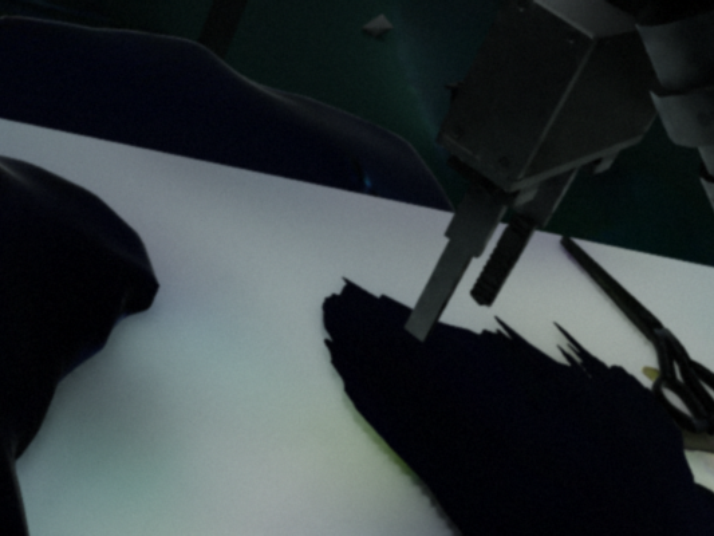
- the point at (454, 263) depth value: 66 centimetres
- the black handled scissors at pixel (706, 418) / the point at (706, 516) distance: 11 centimetres
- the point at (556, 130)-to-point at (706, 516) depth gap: 22 centimetres
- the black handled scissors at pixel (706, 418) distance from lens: 91 centimetres
